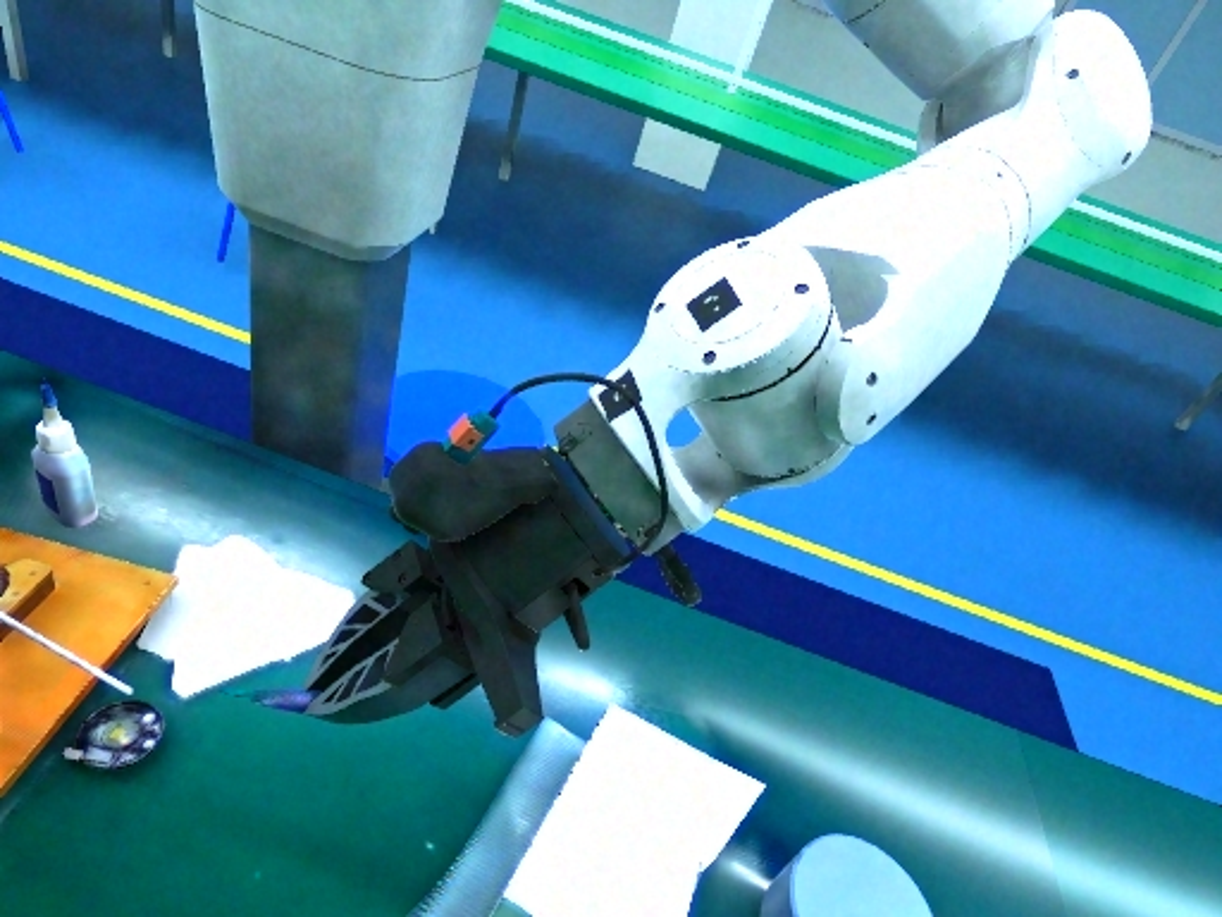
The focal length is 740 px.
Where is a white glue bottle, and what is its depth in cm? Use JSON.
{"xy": [72, 483], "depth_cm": 50.5}
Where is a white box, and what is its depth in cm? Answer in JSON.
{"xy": [621, 853], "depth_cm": 39.1}
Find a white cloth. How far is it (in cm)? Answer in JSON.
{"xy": [204, 617], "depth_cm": 50.1}
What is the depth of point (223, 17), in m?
0.463
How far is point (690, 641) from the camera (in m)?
0.611
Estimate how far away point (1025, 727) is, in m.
1.683
